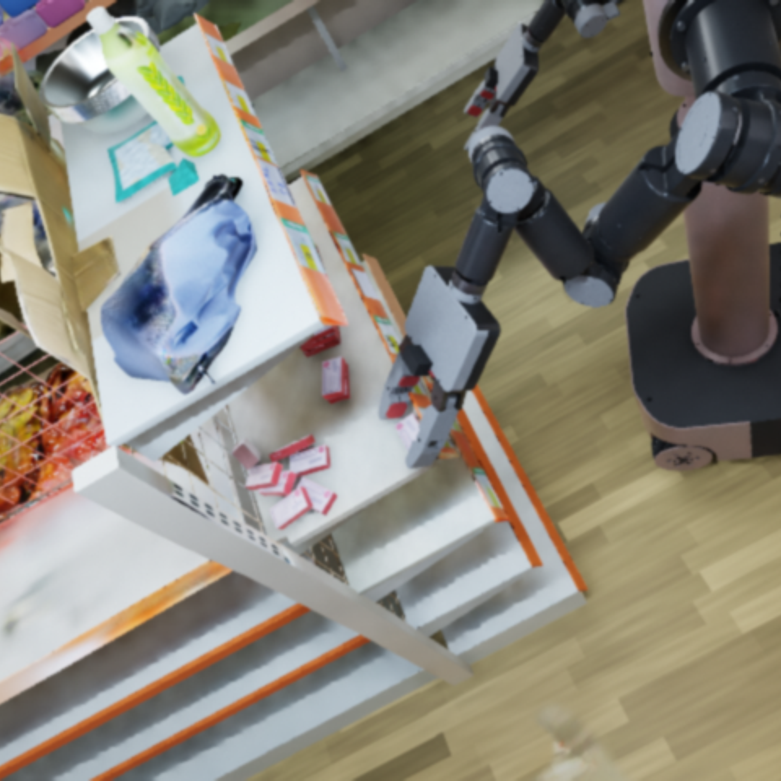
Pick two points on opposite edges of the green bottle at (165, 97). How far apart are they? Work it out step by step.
Real size ≈ 19.3 cm
Endpoints: (108, 31), (211, 149)
Apparent size = √((211 − 108)² + (149 − 31)²) = 157 px
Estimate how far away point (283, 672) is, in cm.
173.6
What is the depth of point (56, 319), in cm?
97.9
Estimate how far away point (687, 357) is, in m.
1.887
